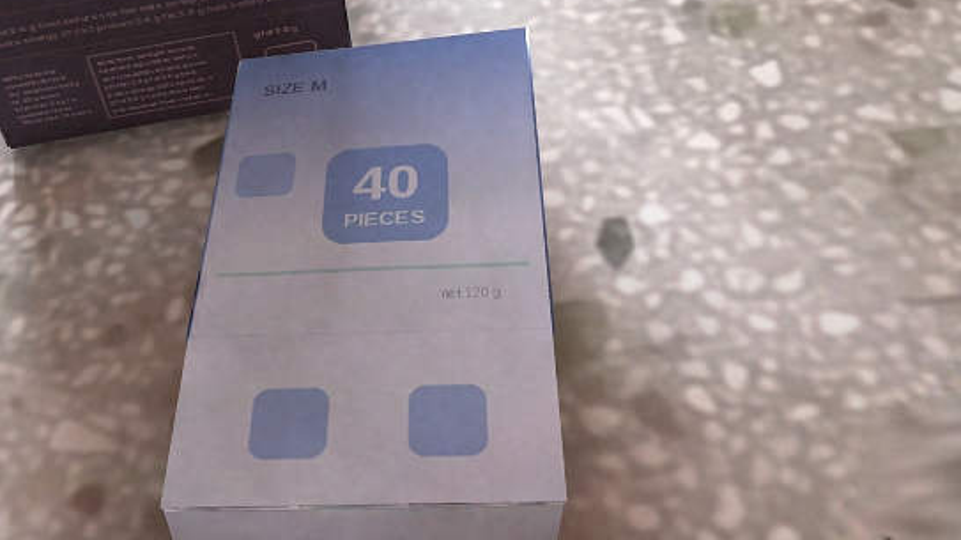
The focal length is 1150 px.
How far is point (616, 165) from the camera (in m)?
0.473
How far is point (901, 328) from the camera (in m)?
0.405
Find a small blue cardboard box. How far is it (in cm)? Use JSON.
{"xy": [333, 275], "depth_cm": 36.9}
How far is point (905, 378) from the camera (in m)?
0.390
